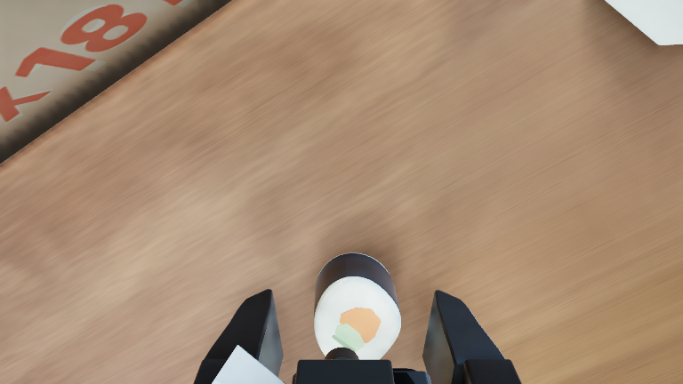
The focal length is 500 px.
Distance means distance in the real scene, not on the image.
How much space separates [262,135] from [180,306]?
3.10 inches

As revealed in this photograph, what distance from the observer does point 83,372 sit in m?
0.210

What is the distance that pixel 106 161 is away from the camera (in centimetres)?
17.8

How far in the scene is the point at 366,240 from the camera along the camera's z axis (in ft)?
0.616

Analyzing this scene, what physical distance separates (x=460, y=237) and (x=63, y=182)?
14.7 cm

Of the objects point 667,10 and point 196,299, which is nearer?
point 667,10

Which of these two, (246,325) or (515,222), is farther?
(515,222)

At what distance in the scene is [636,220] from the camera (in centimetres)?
18.4

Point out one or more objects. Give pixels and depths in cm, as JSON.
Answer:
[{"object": "sushi roll", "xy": [343, 314], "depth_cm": 16.6}]

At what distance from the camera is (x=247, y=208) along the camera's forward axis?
0.184m

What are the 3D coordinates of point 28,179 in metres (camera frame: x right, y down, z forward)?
(-0.113, -0.005, 0.180)

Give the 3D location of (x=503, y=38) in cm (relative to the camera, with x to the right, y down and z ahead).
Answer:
(5.3, -5.0, 16.2)

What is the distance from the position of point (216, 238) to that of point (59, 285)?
0.067 m

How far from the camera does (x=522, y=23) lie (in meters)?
0.160

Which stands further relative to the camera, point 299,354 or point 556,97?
point 299,354

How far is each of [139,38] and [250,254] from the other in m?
0.088

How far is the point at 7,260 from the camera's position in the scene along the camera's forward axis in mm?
192

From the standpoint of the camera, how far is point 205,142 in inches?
6.89
